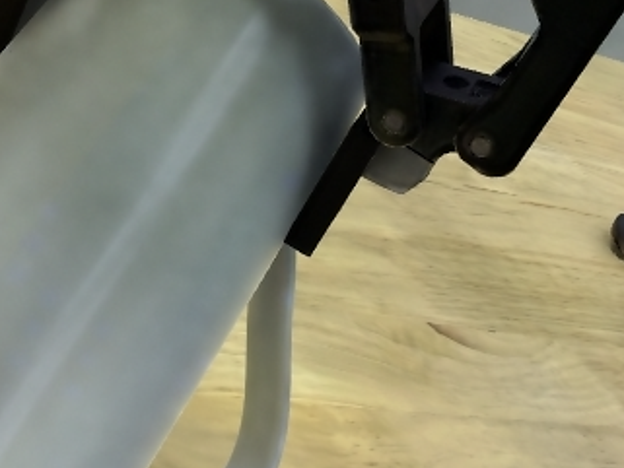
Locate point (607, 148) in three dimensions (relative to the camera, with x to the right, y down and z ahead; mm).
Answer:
(148, -43, 1076)

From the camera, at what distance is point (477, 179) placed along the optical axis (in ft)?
3.053

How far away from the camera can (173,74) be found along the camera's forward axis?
44.1 centimetres

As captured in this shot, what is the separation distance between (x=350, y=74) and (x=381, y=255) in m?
0.341

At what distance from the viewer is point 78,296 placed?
16.73 inches

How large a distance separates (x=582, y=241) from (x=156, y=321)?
0.528m

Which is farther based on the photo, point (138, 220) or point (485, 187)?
point (485, 187)

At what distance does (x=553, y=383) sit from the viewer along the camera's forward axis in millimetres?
795

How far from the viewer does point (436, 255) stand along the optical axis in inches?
32.82

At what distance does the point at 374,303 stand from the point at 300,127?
1.027 feet

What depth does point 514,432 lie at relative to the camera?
742 mm

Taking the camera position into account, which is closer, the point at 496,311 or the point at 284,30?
the point at 284,30

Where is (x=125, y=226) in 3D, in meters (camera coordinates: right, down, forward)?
(-0.037, -0.002, 0.431)

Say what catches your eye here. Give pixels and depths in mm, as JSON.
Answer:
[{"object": "mug", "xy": [236, 100], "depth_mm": 444}]

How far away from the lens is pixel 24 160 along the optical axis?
432 mm

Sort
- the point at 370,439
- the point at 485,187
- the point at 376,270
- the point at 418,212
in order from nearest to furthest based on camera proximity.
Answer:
the point at 370,439 → the point at 376,270 → the point at 418,212 → the point at 485,187

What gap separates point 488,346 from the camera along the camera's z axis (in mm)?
790

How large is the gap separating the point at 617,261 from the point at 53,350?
55.6 cm
